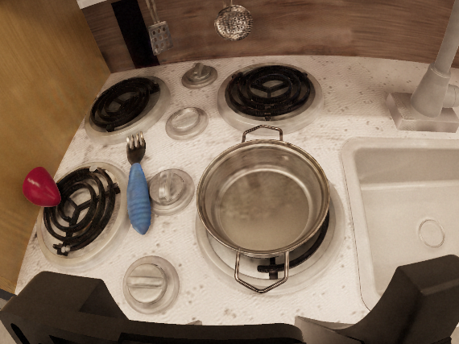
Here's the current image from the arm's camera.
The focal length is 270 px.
**Question:** In the wrist camera image, what side-to-side and up-down translation aligns the tool tip with the silver metal pot at pixel (250, 178) in centimeters?
**Answer:** Right 0.5 cm, then up 5.3 cm.

**Question:** Checking alignment with the grey hanging slotted turner at pixel (163, 49): does the arm go left or right?
**Answer:** Left.

**Question:** If the gripper were to line up with pixel (213, 89), would it shift left or right?
**Answer:** Left.

**Question:** What's the sideways correction so the jaws line up with the blue fork at pixel (141, 217) in centimeters?
**Answer:** Left 9.6 cm.

**Question:** To point the jaws dead-on at the silver hanging strainer at pixel (241, 35), how much should they move horizontally and vertically in the gripper's own frame in centimeters?
**Answer:** Left 0.1 cm, then up 20.0 cm.

**Question:** Hey, is the hand aimed at the stove knob at pixel (145, 292) to within about 4 cm? Answer yes or no.
**Answer:** No.

**Question:** Is the gripper currently to the right of pixel (349, 292), so that it must move left? Answer yes or no.
**Answer:** No.

**Question:** Work out how far left or right pixel (291, 33) is from the claw. Measure in centimeters.
**Answer:** Right 7.3 cm.

